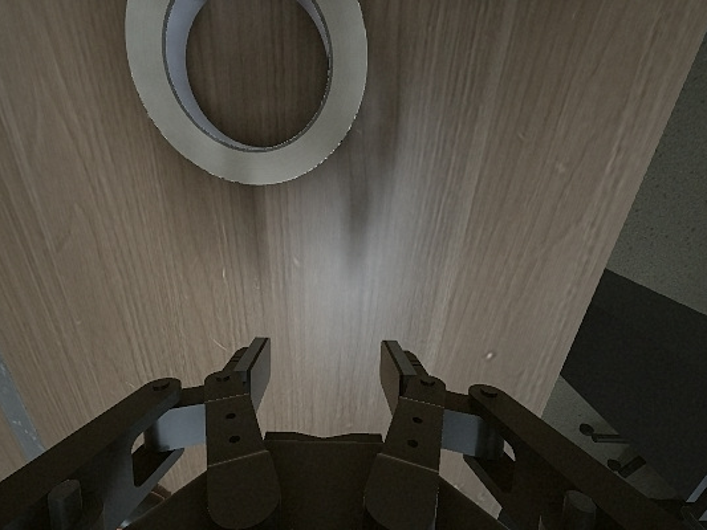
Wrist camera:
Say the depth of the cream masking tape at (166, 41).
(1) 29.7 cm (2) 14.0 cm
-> (2) 14.0 cm
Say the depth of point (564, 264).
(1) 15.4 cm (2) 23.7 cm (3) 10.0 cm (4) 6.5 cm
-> (2) 23.7 cm
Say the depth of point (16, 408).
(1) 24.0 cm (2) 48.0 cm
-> (1) 24.0 cm
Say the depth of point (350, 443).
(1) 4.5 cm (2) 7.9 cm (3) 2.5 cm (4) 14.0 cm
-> (2) 7.9 cm
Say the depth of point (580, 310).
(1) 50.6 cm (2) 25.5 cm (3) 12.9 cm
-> (2) 25.5 cm
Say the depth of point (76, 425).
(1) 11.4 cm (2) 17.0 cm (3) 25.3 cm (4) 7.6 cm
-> (3) 25.3 cm
